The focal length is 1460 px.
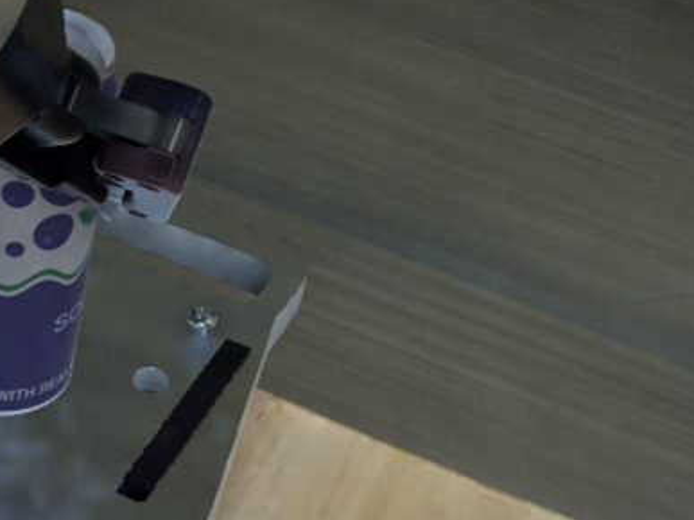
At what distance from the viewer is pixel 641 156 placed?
7.321ft

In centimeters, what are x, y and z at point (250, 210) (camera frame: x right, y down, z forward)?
(-12.9, -6.5, 193.8)

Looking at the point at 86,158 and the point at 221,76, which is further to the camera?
the point at 221,76

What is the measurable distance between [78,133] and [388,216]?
1.630 metres

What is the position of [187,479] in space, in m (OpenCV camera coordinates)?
(-0.058, 0.079, 0.526)

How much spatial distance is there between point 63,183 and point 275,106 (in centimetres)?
175.7

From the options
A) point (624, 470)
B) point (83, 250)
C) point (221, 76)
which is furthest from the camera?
point (221, 76)

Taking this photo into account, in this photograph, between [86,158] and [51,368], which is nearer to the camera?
[86,158]

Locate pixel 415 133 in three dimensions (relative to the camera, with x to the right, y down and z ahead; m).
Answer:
(0.100, -0.187, 2.166)

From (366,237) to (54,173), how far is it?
5.076 feet

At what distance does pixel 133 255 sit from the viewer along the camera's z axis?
5.970 ft

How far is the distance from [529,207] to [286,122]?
372 mm

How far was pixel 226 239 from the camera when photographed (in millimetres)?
641

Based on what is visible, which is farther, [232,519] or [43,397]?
[232,519]

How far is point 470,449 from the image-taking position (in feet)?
5.452

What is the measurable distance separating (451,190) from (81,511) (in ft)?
5.211

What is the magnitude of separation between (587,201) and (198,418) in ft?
5.295

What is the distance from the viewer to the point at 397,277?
1.885 meters

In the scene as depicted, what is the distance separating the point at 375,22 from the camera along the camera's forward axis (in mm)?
2411

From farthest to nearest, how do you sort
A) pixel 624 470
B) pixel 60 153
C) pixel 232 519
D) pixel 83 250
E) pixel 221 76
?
pixel 221 76
pixel 624 470
pixel 232 519
pixel 83 250
pixel 60 153

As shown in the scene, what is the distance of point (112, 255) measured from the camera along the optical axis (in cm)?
61.8

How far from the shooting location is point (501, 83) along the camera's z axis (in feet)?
7.641

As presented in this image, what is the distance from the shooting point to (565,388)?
177.6 cm
